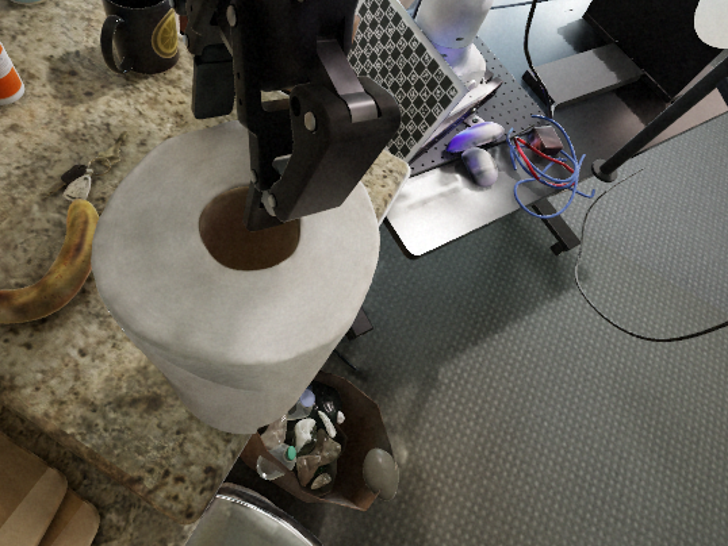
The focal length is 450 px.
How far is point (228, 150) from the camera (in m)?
0.24
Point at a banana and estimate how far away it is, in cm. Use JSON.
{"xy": [77, 243], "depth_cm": 45.8}
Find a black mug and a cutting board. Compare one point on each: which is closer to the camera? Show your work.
Black mug: pixel (138, 6), depth ≈ 60.7 cm
Cutting board: pixel (64, 535), depth ≈ 45.8 cm
Comparison: 45.8 < 60.7
Answer: cutting board
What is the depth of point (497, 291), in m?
1.71
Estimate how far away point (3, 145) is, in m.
0.53
